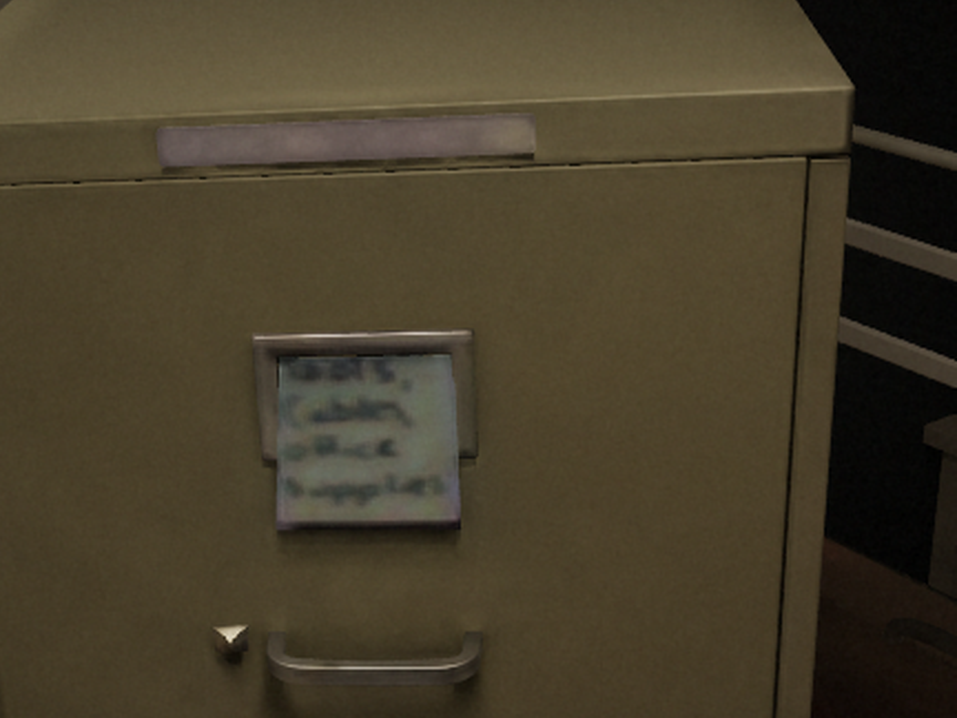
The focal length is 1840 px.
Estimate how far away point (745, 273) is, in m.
0.716
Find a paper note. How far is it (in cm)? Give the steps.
Pixel: (342, 417)
Endpoints: (277, 442), (456, 442)
Size in the image = 456 − 277 = 179 px
Physical size ≈ 7.4 cm
Depth = focal length × physical size ÷ size in the image = 1840 × 7.4 ÷ 179 = 76.1 cm
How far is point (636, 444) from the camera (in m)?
0.754
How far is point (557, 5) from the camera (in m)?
0.840
